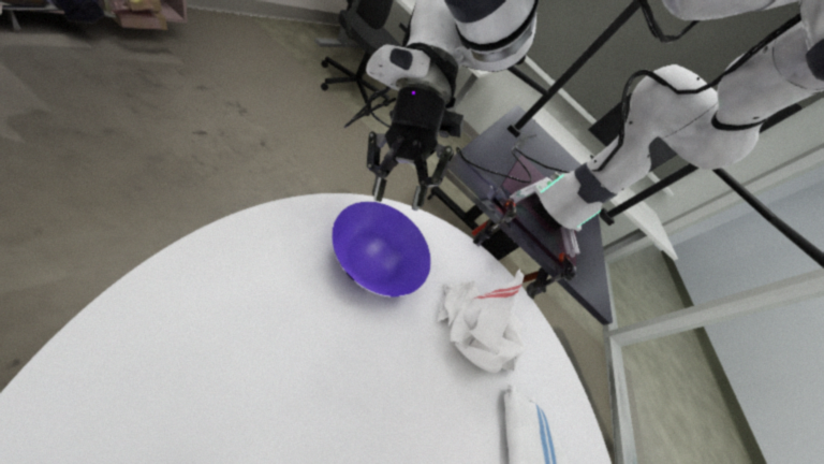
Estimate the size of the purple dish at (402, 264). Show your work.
Actual span ≈ 20.0 cm
Edges: (342, 210), (419, 287)
Span in the image = √((419 - 342)² + (287 - 210)²) = 109 px
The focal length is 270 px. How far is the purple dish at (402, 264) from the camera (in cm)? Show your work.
Distance = focal length · actual span / span in the image = 270 · 20.0 / 109 = 49.5 cm
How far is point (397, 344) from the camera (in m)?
0.459
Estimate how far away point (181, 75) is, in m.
1.476
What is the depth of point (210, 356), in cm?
32.6
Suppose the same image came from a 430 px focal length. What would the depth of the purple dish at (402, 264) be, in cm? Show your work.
Distance = focal length · actual span / span in the image = 430 · 20.0 / 109 = 78.9 cm
